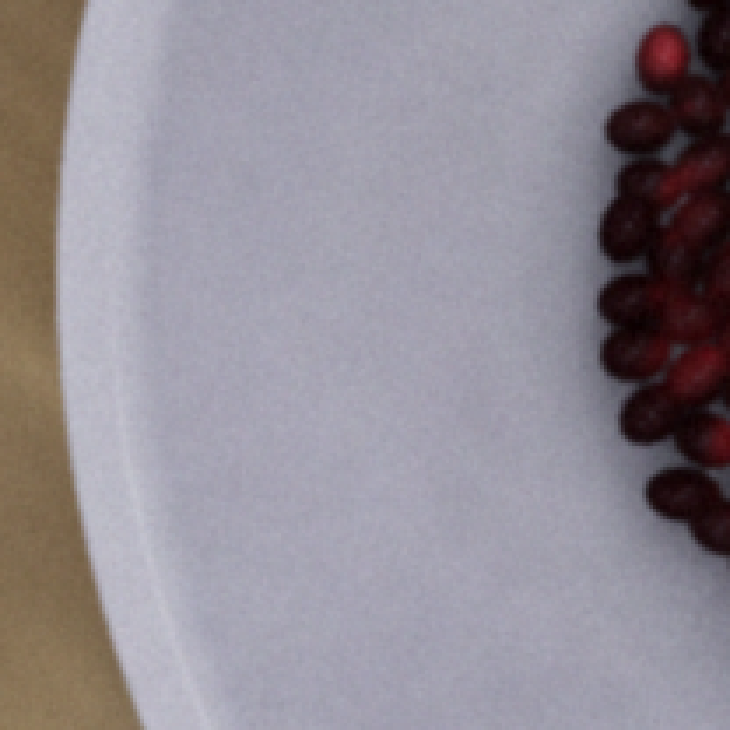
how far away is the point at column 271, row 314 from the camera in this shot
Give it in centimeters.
9.0
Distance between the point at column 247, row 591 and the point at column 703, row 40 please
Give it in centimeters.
6.7
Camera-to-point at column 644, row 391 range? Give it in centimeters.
11.0
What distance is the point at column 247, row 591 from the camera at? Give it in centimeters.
8.3
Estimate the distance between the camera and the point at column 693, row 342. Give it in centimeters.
11.0
